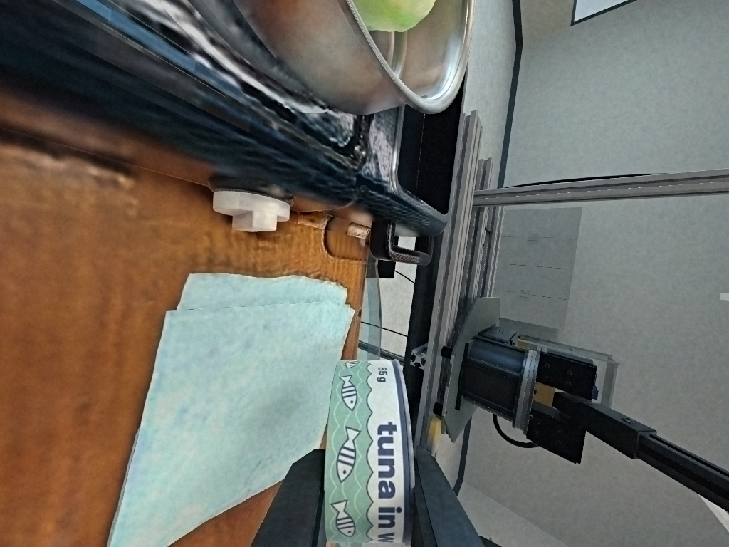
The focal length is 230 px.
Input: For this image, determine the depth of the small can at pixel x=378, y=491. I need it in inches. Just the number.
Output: 2.9
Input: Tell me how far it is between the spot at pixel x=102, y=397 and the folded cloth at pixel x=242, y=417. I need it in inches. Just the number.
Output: 2.2
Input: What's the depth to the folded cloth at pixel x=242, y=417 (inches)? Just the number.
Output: 4.5
